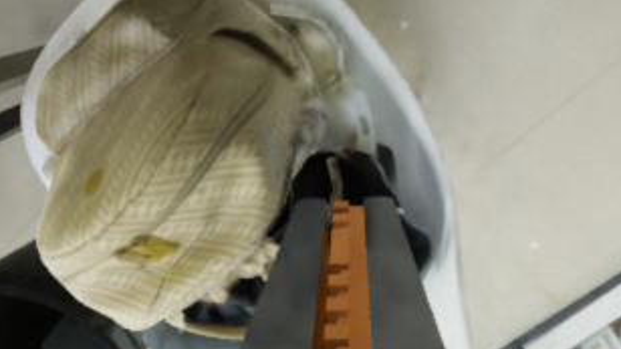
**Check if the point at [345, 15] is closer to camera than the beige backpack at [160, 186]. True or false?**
false

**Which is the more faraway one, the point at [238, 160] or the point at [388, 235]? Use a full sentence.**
Of the pair the point at [238, 160] and the point at [388, 235], the one farther out is the point at [238, 160].

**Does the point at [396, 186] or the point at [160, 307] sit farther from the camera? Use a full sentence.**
In this photo, of the point at [396, 186] and the point at [160, 307], the more distant one is the point at [396, 186].

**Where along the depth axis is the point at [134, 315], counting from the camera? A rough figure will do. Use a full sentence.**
From where the picture was taken, the point at [134, 315] is about 0.45 meters away.

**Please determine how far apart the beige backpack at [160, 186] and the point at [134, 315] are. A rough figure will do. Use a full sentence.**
The actual distance between the beige backpack at [160, 186] and the point at [134, 315] is close to 0.13 meters.

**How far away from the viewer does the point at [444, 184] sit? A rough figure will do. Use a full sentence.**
The distance between the lens and the point at [444, 184] is 0.56 meters.

